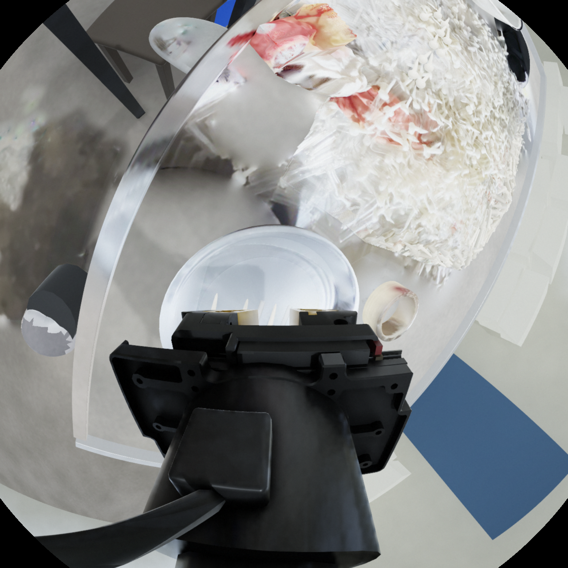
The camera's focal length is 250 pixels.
The z-distance from the camera to the red cloth at (384, 118) is 25.3 cm.
A string stretched from the cream tape roll at (376, 301) to the white cloth at (341, 75) would measure 32.1 cm.
From the viewpoint of this photo, the cream tape roll at (376, 301) is 36.9 cm away.
